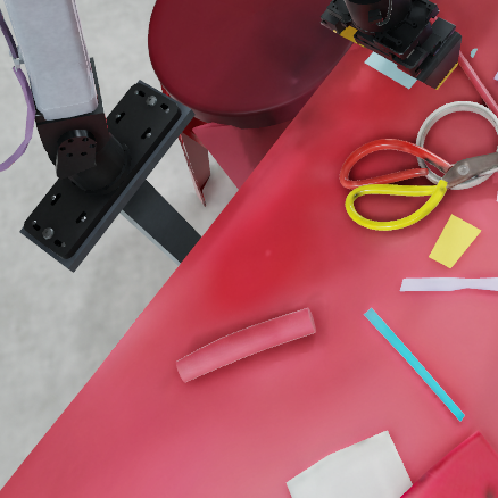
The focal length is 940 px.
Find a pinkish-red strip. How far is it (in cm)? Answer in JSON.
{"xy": [258, 340], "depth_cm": 86.0}
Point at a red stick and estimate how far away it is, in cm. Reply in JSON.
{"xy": [496, 111], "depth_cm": 89.9}
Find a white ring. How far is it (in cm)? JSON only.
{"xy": [443, 110], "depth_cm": 91.5}
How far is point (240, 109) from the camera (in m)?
1.292
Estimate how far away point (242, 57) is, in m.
1.334
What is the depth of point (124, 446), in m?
0.876
